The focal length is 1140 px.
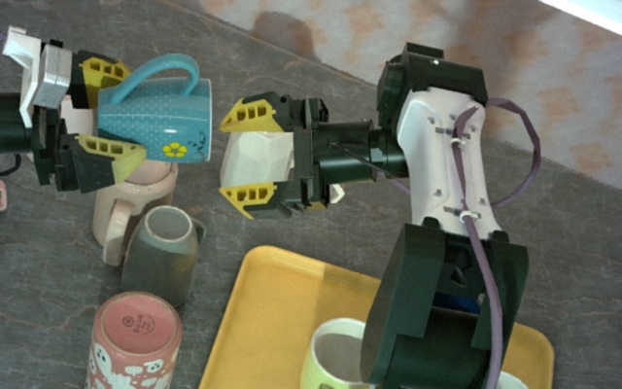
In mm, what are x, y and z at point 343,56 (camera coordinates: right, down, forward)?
(46, -194, 1613)

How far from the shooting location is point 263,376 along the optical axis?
1.244 m

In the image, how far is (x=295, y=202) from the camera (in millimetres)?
1019

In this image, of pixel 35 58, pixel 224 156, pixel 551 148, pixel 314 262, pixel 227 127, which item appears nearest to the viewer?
pixel 35 58

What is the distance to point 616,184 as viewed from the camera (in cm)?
158.1

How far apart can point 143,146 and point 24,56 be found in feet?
0.430

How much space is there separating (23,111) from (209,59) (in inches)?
23.49

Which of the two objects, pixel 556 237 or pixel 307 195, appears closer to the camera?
pixel 307 195

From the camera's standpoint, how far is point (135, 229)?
1.242 metres

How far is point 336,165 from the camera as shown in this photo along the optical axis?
3.371 ft

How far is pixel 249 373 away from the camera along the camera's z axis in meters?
1.243

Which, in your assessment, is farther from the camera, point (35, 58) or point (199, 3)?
point (199, 3)

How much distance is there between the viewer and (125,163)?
1.034 meters

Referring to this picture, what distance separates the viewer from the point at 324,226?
1416 millimetres

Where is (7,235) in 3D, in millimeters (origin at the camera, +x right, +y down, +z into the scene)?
(-346, 47, 1301)

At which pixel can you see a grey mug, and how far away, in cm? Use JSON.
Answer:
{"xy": [174, 235], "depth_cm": 122.3}

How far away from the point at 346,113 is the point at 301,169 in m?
0.556

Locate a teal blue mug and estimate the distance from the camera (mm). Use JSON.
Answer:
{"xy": [172, 113], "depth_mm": 1035}

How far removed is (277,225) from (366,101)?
280 mm
